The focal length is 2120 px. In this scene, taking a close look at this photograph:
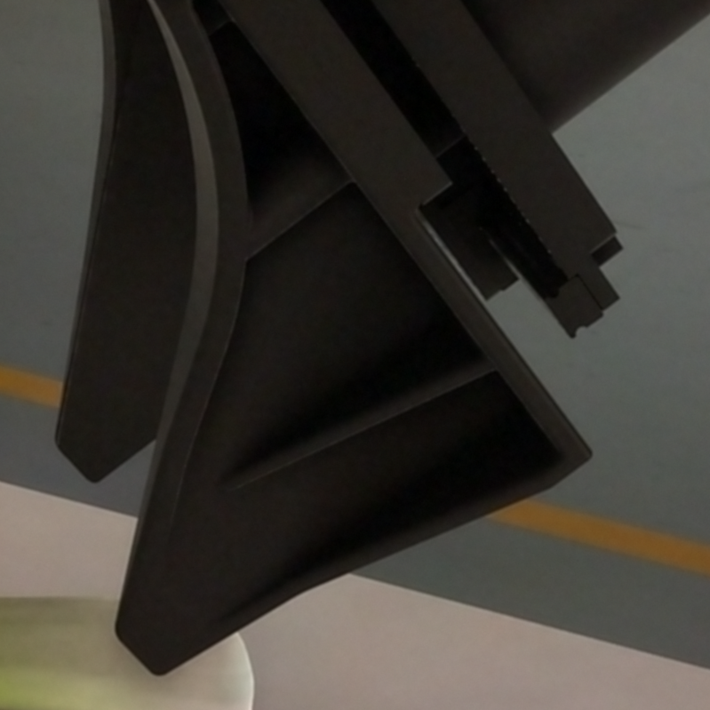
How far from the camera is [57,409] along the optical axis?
218.0cm

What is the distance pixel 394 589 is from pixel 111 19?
167mm

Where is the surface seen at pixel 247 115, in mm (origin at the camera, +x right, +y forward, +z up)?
(-15, 298, 34)

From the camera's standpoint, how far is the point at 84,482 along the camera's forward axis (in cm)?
204.7

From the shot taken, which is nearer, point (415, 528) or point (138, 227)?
point (415, 528)

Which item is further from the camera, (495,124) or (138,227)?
(138,227)

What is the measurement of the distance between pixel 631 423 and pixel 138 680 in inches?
77.26

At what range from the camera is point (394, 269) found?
315 millimetres

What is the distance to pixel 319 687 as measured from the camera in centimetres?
43.9

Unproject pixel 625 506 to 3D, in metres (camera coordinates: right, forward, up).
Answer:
(0.271, 2.126, -0.152)

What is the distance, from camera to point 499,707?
0.440 meters

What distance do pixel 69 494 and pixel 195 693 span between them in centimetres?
167.2

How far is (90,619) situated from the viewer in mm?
374

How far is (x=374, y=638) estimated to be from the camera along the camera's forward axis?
18.06 inches

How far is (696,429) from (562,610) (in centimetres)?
44.4

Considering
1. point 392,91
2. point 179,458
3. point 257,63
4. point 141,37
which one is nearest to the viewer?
point 257,63

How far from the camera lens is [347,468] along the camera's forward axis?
33.0 cm

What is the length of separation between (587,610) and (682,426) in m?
0.427

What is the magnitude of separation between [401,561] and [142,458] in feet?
0.975

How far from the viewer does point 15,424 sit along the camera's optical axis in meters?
2.140

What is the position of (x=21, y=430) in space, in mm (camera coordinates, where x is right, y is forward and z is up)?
(-336, 2129, -76)

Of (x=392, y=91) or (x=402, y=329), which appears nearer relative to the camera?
(x=402, y=329)

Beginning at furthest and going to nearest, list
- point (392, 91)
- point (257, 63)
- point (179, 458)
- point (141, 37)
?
1. point (141, 37)
2. point (392, 91)
3. point (179, 458)
4. point (257, 63)
